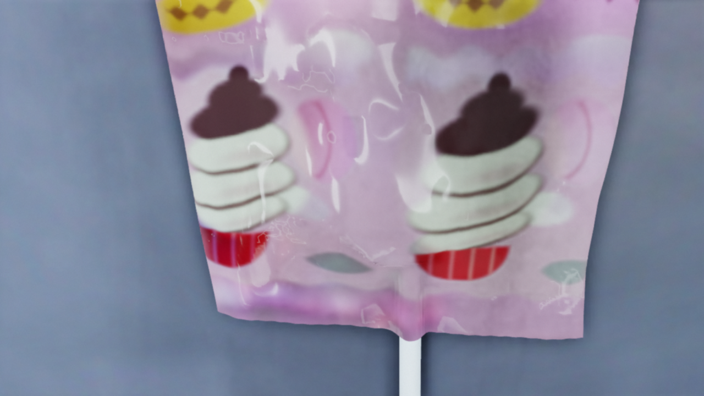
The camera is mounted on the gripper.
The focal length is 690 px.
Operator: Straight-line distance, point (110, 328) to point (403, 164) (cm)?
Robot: 5.3
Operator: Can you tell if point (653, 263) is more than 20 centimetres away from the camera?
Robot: No
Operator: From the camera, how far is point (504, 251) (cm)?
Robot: 9.1
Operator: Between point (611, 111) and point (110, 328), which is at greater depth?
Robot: point (110, 328)
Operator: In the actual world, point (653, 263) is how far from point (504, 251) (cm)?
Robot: 2.4
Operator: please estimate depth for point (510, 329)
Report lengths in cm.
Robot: 9.8
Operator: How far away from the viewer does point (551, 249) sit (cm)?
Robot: 9.1
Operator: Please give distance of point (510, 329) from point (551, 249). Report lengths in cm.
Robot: 1.4
